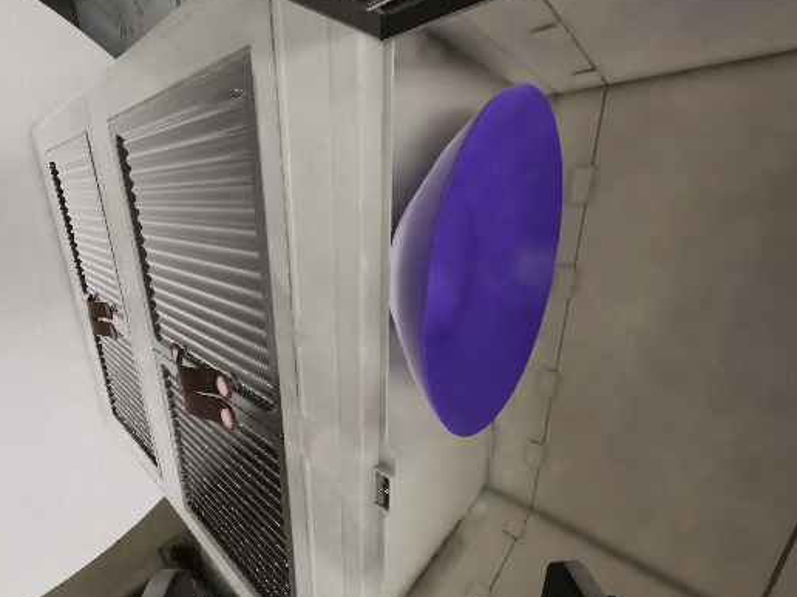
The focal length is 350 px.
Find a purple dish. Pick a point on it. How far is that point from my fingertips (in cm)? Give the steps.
Where the fingertips would meet: pixel (368, 536), depth ≈ 9.9 cm
Purple dish: pixel (504, 256), depth ≈ 28.3 cm
Ahead = object depth - fingertip depth = 28.3 - 9.9 = 18.4 cm
Right of the fingertips ≈ 11.7 cm
Down from the fingertips ≈ -10.6 cm
Straight-line distance = sqrt(ahead^2 + right^2 + down^2) = sqrt(18.4^2 + 11.7^2 + (-10.6)^2) = 24.2 cm
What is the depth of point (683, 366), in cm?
29.7
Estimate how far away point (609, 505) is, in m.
0.362
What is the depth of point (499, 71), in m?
0.258
